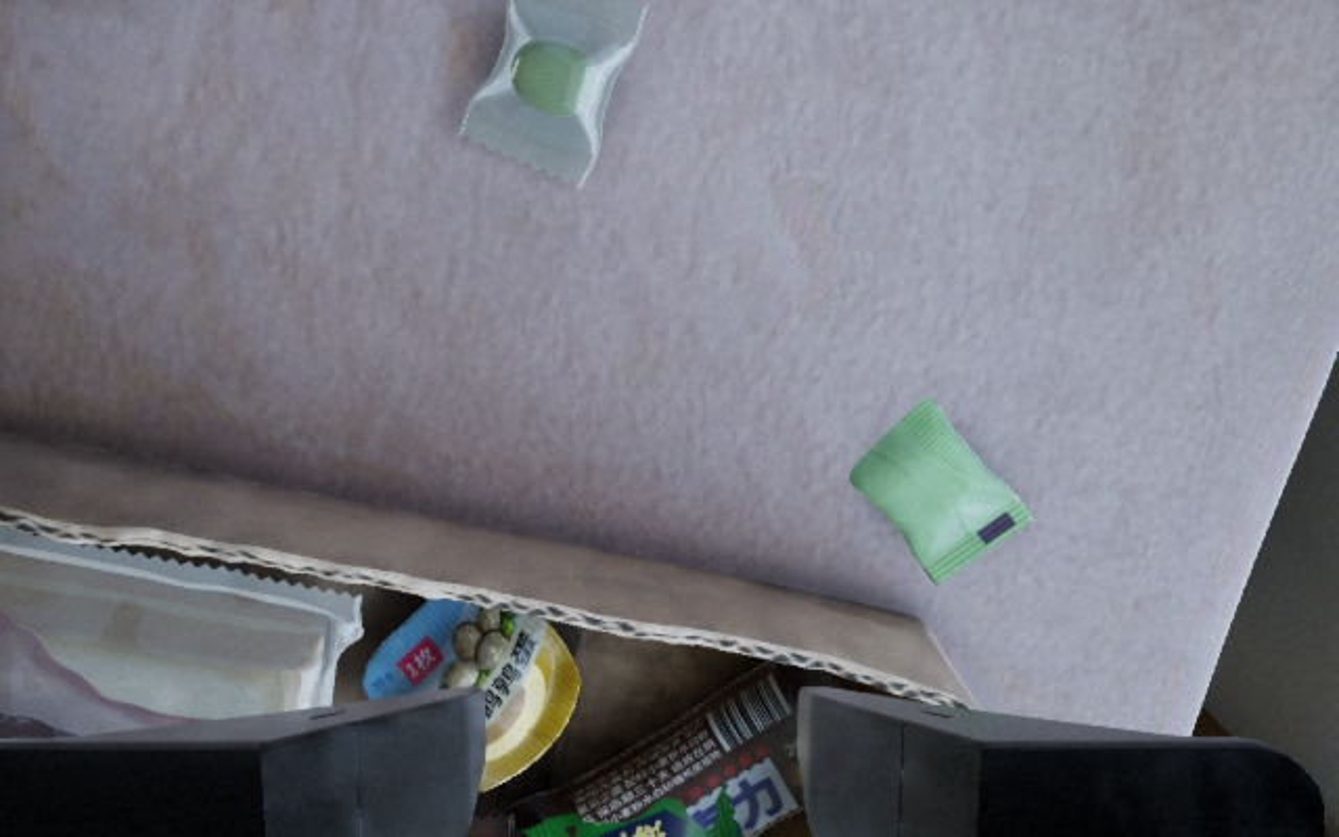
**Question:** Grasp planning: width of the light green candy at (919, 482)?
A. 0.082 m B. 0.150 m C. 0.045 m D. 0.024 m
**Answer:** D

